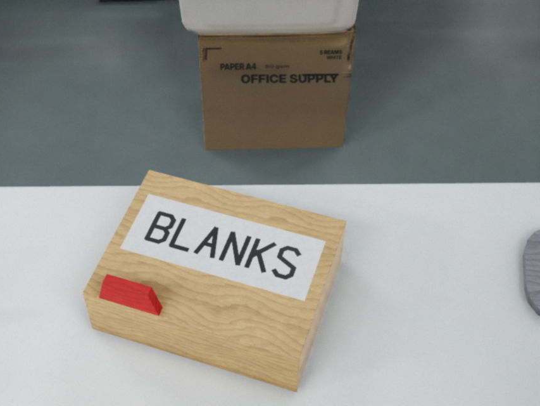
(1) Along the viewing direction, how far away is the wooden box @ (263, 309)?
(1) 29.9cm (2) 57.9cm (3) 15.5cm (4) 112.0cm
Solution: 2
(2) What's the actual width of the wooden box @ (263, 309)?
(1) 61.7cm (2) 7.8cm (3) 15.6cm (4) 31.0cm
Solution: 3
